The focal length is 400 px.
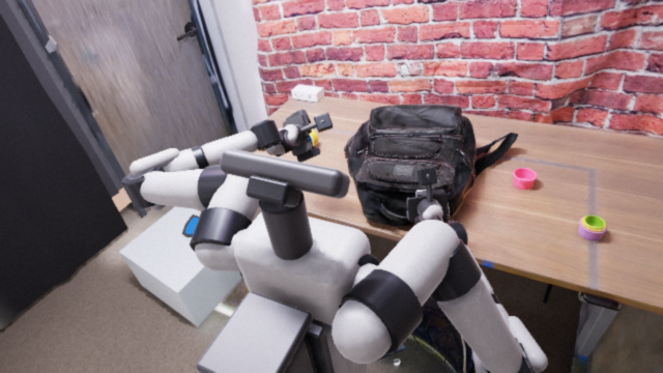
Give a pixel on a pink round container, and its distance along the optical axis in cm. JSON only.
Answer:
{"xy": [520, 177], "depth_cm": 126.7}

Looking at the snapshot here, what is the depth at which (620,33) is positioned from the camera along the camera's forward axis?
125.3 cm

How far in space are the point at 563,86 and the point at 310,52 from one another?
1.020 meters

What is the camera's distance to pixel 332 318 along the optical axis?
0.580 metres

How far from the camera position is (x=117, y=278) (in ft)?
7.522

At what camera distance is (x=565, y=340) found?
5.652 feet

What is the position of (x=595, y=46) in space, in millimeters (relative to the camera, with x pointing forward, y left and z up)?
(1279, -853, 454)

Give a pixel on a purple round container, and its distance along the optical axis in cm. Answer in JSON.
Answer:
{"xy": [581, 230], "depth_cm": 105.2}

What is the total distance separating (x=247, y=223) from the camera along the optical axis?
2.179 feet

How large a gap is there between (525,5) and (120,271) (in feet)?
7.896

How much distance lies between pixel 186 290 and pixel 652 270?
1.726 meters

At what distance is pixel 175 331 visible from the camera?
1.977 meters

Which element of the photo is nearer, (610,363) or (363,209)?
(363,209)

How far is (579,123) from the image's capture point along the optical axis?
1.473 meters

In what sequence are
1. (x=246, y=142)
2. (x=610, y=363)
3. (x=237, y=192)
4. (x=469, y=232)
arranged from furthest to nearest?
(x=610, y=363)
(x=469, y=232)
(x=246, y=142)
(x=237, y=192)

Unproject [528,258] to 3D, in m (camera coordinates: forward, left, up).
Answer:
(1.025, -0.512, -0.187)

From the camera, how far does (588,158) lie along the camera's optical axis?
1.308m

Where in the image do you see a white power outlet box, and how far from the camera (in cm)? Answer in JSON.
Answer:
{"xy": [311, 96], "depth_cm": 182.1}

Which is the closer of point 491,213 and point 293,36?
point 491,213

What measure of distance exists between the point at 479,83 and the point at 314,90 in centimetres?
71.8
